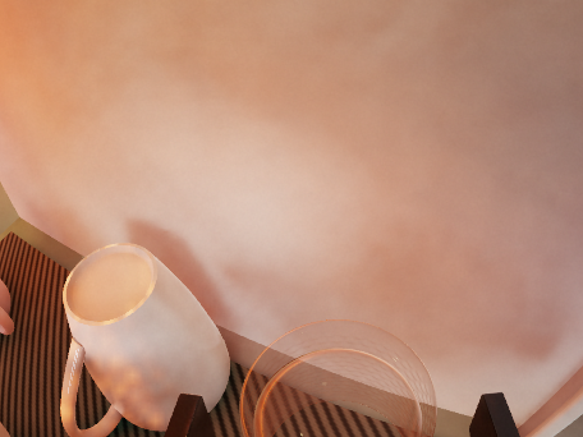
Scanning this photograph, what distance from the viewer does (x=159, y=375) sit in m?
0.167

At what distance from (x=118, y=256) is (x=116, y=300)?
2.7cm

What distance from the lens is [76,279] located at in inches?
6.71

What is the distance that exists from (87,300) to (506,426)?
0.167 metres

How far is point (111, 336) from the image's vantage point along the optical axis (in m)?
0.151

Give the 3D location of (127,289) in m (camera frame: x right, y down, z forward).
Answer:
(-0.073, 0.031, 0.166)

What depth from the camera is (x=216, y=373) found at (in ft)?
0.655

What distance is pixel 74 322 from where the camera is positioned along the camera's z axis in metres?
0.152

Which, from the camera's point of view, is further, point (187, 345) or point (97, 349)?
point (187, 345)

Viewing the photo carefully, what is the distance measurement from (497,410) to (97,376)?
167 mm

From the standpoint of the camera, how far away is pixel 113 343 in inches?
6.01

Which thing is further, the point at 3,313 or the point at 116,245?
the point at 3,313

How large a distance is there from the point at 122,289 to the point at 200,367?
0.054m

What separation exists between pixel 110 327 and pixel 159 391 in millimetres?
43

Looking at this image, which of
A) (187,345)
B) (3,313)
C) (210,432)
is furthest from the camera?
(3,313)

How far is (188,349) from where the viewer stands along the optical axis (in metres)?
0.178

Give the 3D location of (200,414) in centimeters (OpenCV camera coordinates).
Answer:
(-2.9, 5.9, 11.0)

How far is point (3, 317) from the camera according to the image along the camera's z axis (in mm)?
219

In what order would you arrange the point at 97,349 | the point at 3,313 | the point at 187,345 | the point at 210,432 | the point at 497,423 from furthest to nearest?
the point at 3,313 > the point at 187,345 > the point at 97,349 > the point at 210,432 > the point at 497,423

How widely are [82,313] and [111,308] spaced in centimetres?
1.5

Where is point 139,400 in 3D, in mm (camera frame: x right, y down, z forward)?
(-74, 86, 171)

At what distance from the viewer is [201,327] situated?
190 millimetres

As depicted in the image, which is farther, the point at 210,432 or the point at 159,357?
the point at 159,357
